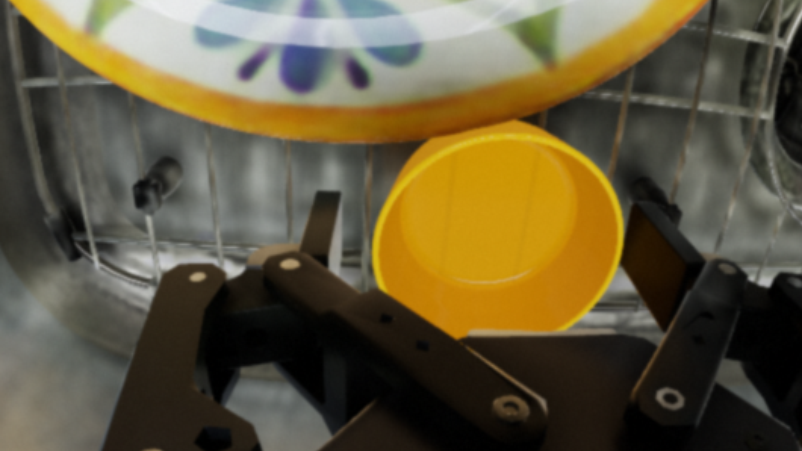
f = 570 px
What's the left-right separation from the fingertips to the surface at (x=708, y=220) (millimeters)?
Approximately 108 mm to the right.
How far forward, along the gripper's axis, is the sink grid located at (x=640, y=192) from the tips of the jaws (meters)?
0.026 m.
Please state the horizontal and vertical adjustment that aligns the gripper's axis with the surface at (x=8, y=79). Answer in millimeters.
It's 171 mm to the left and 39 mm up in the gripper's frame.
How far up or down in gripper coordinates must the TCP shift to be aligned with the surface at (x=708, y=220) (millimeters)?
Shift 21 mm down.
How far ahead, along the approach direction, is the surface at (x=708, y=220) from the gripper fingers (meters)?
0.035 m in the pointing direction.
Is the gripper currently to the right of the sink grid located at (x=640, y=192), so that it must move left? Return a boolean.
False
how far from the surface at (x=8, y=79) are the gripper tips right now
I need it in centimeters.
The surface at (x=8, y=79) is 17.7 cm away.
